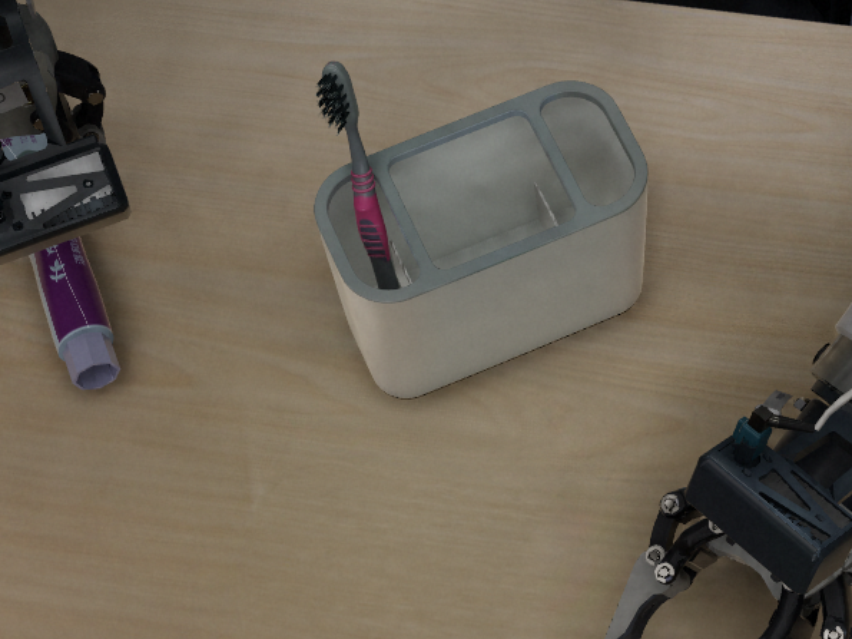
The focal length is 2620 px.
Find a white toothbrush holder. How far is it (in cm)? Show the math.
Location: (514, 182)
Edges: (339, 297), (648, 174)
Apparent size = sqrt((648 - 339)^2 + (297 - 174)^2) = 333 px
Actual size ≈ 15.3 cm
Distance = focal length * actual size / apparent size = 2620 * 15.3 / 333 = 120.4 cm
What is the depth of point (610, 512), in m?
1.25
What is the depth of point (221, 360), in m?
1.30
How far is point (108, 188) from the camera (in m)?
1.15
